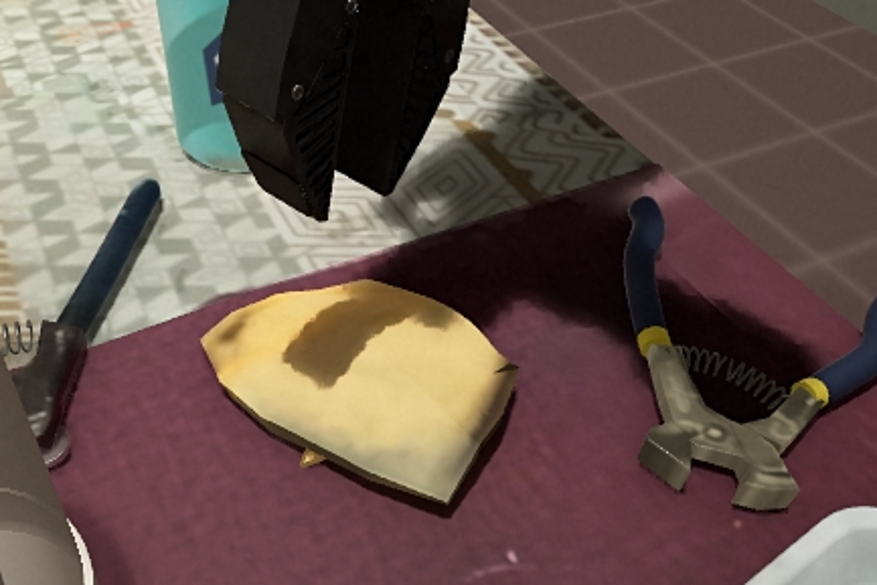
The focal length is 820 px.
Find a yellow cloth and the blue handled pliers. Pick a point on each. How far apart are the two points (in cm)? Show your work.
Yellow cloth: at (333, 355), depth ≈ 34.0 cm
Blue handled pliers: at (685, 426), depth ≈ 33.9 cm
Offset across the image ≈ 14.9 cm
Depth offset = 34.0 - 33.9 = 0.1 cm
Total distance = √(offset across the image² + depth offset²) = √(14.9² + 0.1²) = 14.9 cm
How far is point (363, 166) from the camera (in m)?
0.289
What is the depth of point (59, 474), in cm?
33.4
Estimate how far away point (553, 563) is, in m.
0.312
